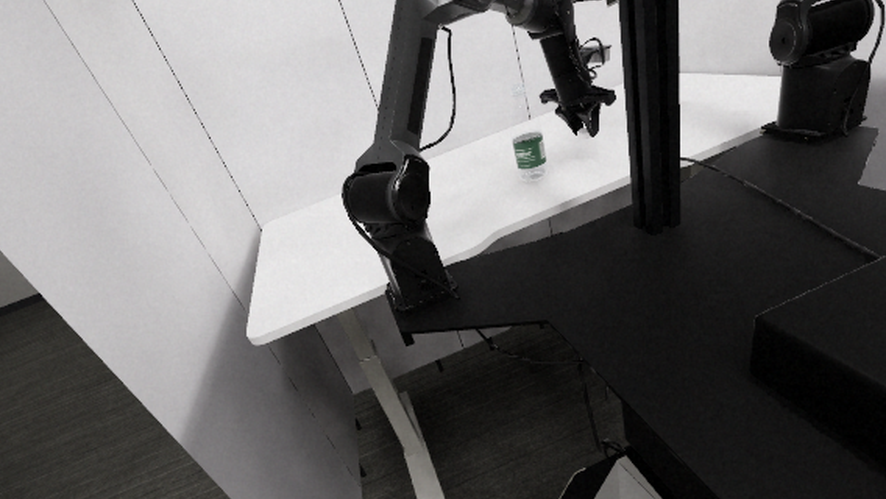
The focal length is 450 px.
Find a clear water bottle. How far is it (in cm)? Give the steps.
Position in the image: (521, 136)
Edge pixels: (517, 82), (534, 180)
Size in pixels = √((534 − 517)² + (180 − 82)²) = 99 px
Actual size ≈ 17.9 cm
Distance from the camera = focal length × actual size ÷ size in pixels = 450 × 17.9 ÷ 99 = 81.4 cm
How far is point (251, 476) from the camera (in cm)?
69.5
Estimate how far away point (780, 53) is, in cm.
61.2
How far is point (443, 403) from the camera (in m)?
1.517
